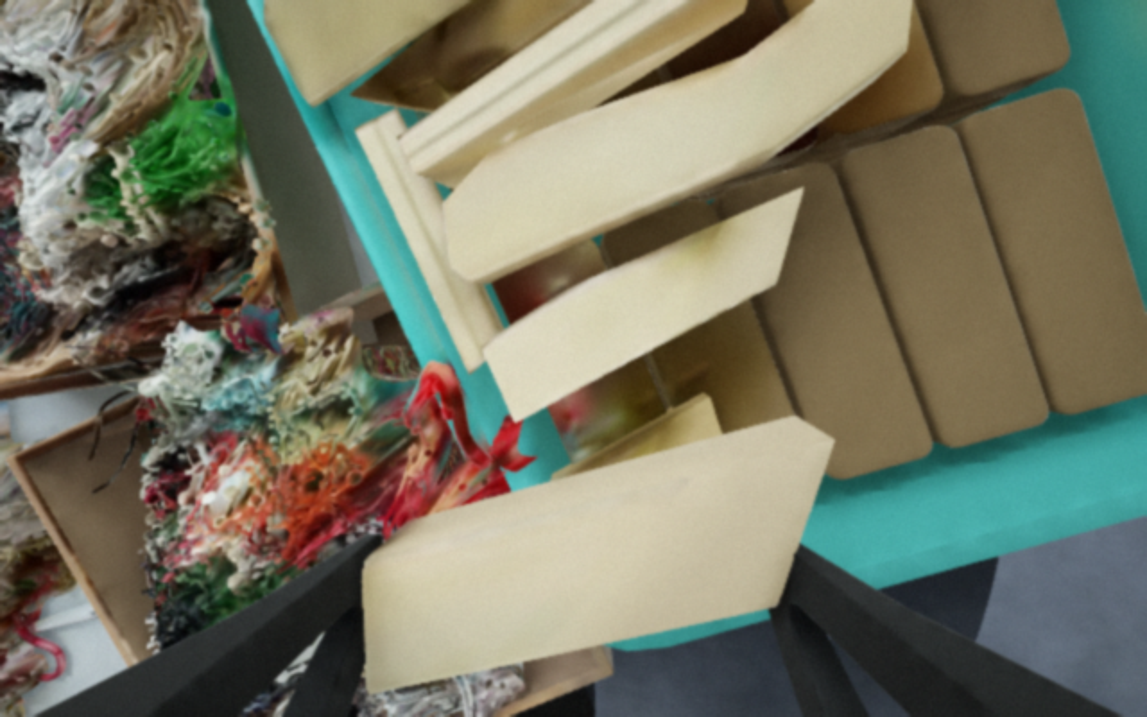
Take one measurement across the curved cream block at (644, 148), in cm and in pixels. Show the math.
Actual size ≈ 15.0 cm
Opposite edges: (446, 240), (910, 27)
Size in pixels = √((910 − 446)² + (240 − 27)²) = 511 px
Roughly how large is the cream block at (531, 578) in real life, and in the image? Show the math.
Actual size ≈ 9.5 cm
Opposite edges: (363, 624), (813, 503)
Size in pixels = √((813 − 363)² + (624 − 503)²) = 466 px
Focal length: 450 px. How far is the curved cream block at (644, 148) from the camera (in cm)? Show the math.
Depth = focal length × actual size / size in pixels = 450 × 15.0 / 511 = 13.2 cm
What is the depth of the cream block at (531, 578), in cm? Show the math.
Depth = focal length × actual size / size in pixels = 450 × 9.5 / 466 = 9.2 cm
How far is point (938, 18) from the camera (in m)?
0.178
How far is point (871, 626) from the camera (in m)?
0.066
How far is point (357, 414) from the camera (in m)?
0.172
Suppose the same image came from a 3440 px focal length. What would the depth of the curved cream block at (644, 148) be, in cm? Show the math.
Depth = focal length × actual size / size in pixels = 3440 × 15.0 / 511 = 101.0 cm
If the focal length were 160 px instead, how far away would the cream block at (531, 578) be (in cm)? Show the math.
Depth = focal length × actual size / size in pixels = 160 × 9.5 / 466 = 3.3 cm
